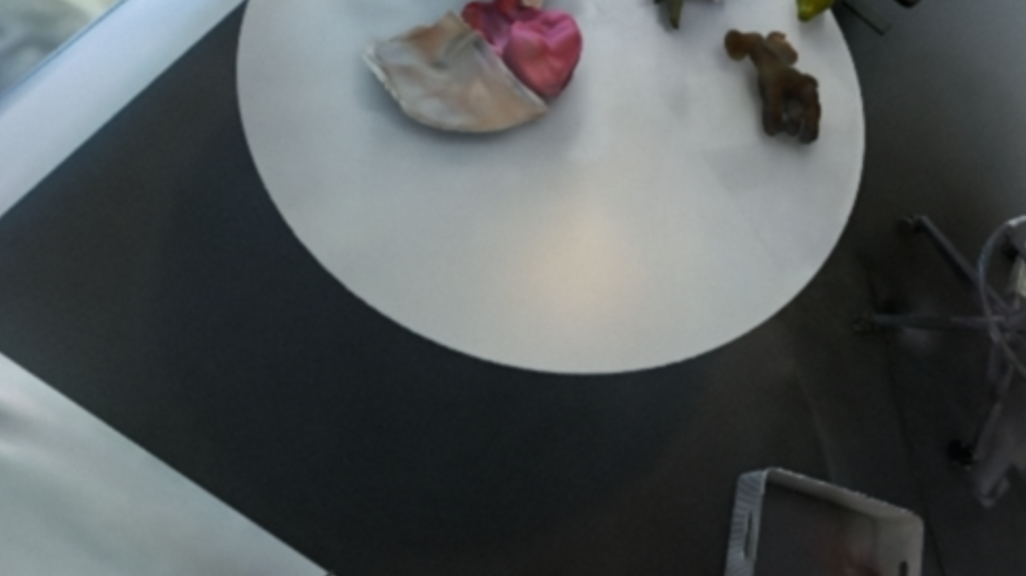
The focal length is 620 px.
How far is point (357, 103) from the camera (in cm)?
90.5
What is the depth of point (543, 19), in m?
0.956
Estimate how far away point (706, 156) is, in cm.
98.4
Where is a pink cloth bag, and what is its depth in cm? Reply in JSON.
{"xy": [555, 42], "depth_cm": 91.5}
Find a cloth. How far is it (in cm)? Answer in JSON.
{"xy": [442, 82], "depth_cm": 89.7}
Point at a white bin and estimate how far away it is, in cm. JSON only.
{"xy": [813, 570], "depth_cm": 149.7}
